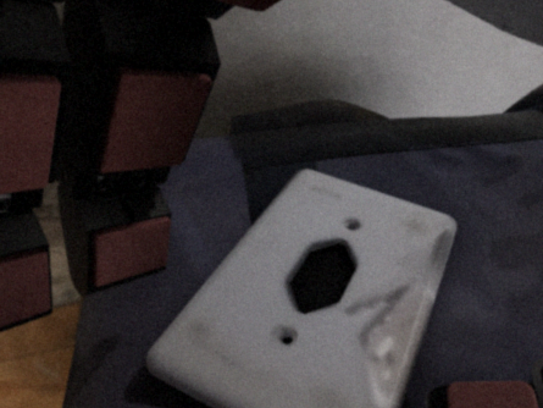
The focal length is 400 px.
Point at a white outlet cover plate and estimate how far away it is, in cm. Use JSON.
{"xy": [398, 264], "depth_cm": 16.2}
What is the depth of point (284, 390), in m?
0.125
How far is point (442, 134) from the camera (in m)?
0.241
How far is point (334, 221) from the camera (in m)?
0.177
